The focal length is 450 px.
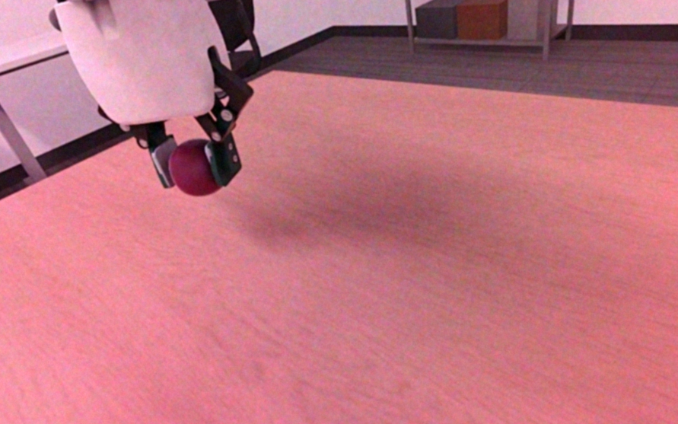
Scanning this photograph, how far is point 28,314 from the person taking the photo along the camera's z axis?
17.50 inches

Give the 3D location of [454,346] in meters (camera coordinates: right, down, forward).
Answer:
(0.082, 0.095, 0.316)

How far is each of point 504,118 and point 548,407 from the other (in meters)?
0.41

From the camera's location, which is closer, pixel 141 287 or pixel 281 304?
pixel 281 304

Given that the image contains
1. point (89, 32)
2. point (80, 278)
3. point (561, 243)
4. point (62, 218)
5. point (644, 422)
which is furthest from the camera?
point (62, 218)

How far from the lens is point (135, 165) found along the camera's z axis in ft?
2.29

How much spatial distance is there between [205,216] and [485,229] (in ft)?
1.04

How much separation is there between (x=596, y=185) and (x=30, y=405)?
527mm

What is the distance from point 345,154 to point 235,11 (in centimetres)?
175.2

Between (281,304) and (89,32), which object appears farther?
(281,304)

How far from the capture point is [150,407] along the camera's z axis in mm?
326

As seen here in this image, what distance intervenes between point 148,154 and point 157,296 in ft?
1.22

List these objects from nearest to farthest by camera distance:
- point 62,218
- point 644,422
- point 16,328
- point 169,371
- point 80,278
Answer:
point 644,422
point 169,371
point 16,328
point 80,278
point 62,218

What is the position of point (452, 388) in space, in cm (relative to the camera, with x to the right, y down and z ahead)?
(7.4, 11.5, 29.0)

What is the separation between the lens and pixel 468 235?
0.41m

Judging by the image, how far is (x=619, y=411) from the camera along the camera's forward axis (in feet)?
0.84

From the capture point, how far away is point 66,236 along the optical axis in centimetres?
55.7

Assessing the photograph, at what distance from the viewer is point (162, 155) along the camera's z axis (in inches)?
15.93

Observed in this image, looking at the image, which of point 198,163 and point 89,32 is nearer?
point 89,32

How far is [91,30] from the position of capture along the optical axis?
0.32 m

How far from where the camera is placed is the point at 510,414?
0.882 ft

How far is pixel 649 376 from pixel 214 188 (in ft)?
1.16

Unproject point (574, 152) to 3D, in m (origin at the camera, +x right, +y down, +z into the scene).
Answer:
(0.262, -0.066, 0.489)
